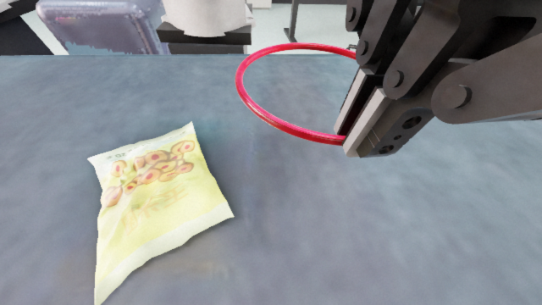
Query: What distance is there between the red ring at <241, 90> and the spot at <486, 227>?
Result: 0.221 m
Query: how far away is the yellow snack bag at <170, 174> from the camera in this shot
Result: 0.139 m
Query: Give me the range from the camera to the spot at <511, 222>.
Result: 0.144 m
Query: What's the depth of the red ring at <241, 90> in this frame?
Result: 0.113 m
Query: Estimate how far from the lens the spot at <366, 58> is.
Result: 0.067 m
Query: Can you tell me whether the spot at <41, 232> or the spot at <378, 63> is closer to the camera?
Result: the spot at <378, 63>
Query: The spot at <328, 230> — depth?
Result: 0.133 m
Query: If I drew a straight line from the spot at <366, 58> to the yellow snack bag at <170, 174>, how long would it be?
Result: 0.148 m
